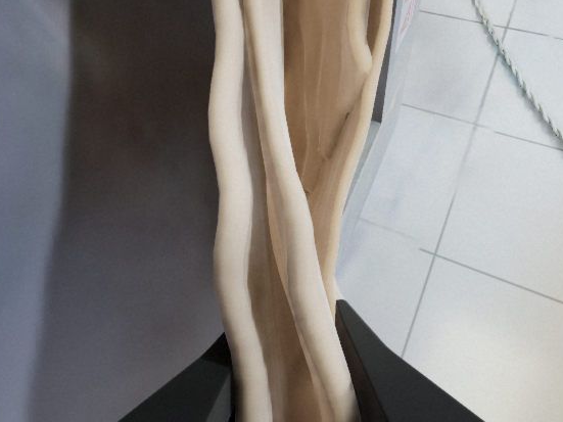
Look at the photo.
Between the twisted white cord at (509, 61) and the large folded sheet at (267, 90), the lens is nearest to the large folded sheet.
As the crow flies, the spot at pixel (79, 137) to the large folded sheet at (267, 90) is 8.9 cm.
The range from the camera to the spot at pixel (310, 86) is 20.4 cm.
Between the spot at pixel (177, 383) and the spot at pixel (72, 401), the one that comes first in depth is the spot at pixel (177, 383).
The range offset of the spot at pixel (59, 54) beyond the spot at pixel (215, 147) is 4.7 cm.
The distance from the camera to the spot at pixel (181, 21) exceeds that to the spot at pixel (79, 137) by 6.3 cm.
